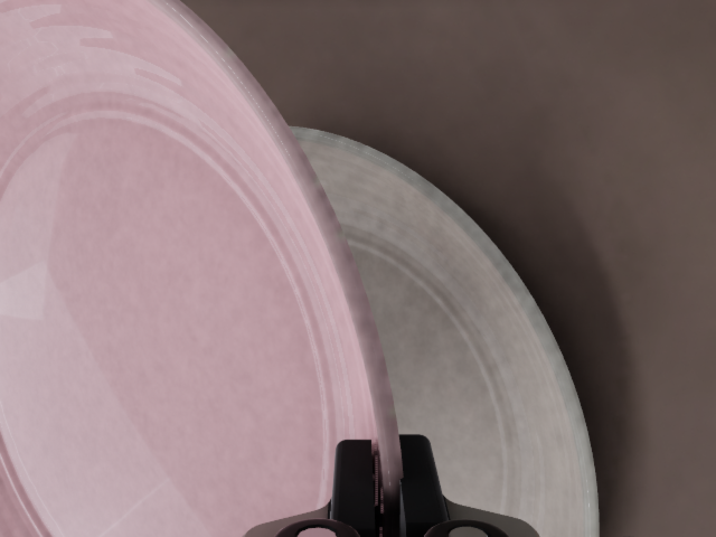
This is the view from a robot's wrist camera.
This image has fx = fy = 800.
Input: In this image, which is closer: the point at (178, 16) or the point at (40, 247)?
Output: the point at (178, 16)
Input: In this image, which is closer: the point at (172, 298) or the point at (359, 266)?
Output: the point at (172, 298)
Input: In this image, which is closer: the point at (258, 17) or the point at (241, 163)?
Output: the point at (241, 163)
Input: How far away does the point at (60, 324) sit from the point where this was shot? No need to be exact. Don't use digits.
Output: twenty-one centimetres
